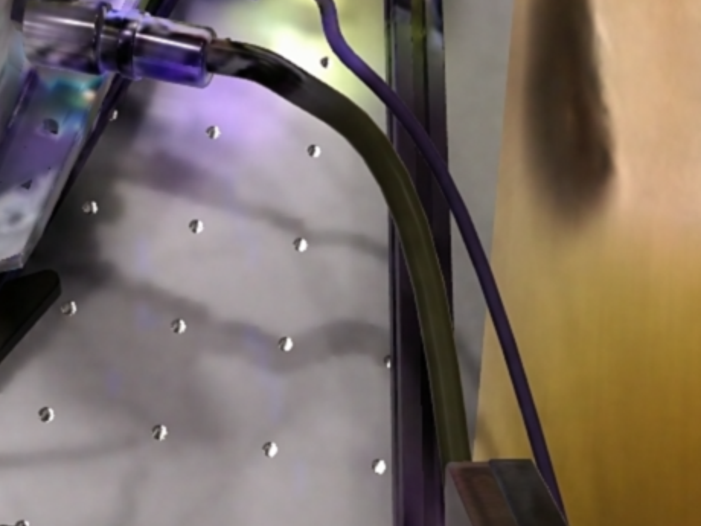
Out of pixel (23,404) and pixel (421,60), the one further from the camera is pixel (421,60).
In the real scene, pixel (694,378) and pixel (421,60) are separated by 17 cm, point to point.
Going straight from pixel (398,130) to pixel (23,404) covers 17 cm.
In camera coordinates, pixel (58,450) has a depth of 38 cm.
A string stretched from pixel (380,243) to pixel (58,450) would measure 14 cm.
